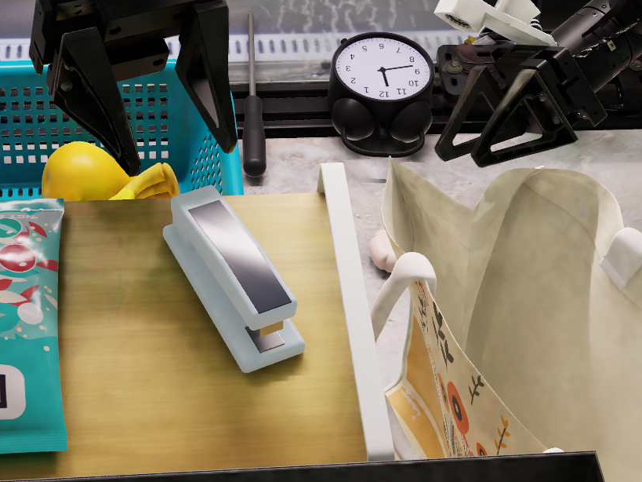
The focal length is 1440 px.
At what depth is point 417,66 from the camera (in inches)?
52.11

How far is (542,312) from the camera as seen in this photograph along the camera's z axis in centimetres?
96.4

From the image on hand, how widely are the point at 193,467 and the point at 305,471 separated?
0.075 m

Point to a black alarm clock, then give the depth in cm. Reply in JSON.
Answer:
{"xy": [368, 84], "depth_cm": 130.3}

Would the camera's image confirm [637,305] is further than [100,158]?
No

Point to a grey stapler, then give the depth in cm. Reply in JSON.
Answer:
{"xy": [254, 300], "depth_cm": 71.0}

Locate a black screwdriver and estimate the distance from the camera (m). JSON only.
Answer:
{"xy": [256, 158], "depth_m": 1.267}

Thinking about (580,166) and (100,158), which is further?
(580,166)

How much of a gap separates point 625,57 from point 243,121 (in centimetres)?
38.6

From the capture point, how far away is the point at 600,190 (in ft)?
3.015

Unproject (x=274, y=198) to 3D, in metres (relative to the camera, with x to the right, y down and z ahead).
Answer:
(-0.026, -0.024, 0.815)

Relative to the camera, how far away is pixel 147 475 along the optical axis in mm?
634

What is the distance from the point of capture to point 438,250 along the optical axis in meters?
0.943

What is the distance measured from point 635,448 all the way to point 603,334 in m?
0.074

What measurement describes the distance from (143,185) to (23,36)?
28.7 cm

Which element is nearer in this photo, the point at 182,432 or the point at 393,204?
the point at 182,432

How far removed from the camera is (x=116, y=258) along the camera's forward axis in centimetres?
77.7

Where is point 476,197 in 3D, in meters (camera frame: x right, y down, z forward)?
(0.139, -0.039, 1.286)

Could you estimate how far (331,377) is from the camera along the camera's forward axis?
736 mm

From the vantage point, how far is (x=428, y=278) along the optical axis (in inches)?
33.77
